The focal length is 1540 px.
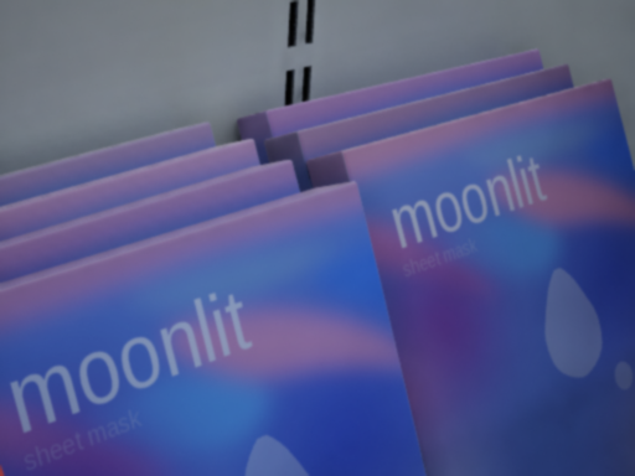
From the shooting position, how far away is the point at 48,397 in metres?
0.384

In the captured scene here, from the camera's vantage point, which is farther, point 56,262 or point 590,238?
point 590,238

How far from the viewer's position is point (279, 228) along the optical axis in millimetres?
438

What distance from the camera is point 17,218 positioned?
0.426 m

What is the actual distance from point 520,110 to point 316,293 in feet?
0.454

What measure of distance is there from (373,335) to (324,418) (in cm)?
3.1

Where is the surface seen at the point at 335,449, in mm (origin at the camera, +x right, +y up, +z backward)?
(5, -61, -445)

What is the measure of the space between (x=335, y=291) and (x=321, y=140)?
3.02 inches

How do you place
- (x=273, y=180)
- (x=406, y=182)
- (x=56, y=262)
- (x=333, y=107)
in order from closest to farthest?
1. (x=56, y=262)
2. (x=273, y=180)
3. (x=406, y=182)
4. (x=333, y=107)

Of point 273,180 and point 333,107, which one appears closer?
point 273,180

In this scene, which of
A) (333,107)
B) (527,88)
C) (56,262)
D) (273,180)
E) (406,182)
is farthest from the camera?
(527,88)

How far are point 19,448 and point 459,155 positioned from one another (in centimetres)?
20.5

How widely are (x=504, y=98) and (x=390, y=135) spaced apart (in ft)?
0.202

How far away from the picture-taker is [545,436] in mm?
532

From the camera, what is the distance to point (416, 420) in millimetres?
495

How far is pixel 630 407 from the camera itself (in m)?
0.564

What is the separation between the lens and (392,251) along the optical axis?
0.497 m

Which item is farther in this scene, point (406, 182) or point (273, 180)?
point (406, 182)

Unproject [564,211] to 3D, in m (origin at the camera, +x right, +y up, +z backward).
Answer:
(0.089, 0.010, -0.554)

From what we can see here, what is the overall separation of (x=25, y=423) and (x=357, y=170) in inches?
6.17

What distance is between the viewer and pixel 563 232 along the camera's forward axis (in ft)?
1.812

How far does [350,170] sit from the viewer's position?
19.29 inches

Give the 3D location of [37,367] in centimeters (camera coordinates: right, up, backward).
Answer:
(-6.9, -3.2, -38.2)
